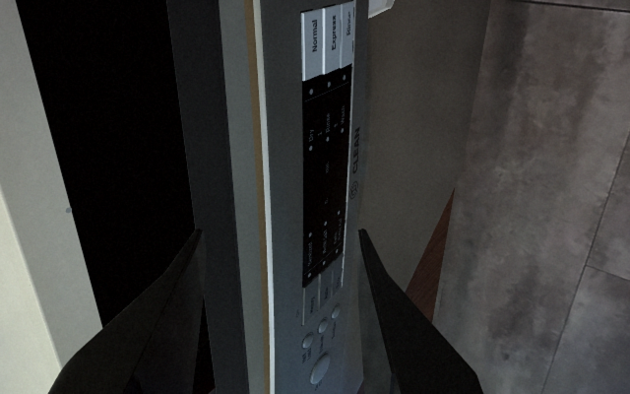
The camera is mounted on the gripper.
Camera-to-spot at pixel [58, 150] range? 89.7 centimeters
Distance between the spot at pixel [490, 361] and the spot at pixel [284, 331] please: 106.4 centimeters
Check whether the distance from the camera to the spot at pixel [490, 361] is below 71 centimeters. Nope
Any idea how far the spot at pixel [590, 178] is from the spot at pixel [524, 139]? 13.4 centimeters
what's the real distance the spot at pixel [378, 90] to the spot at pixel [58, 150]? 74.4 centimeters
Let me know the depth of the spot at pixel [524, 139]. 94.9 centimeters
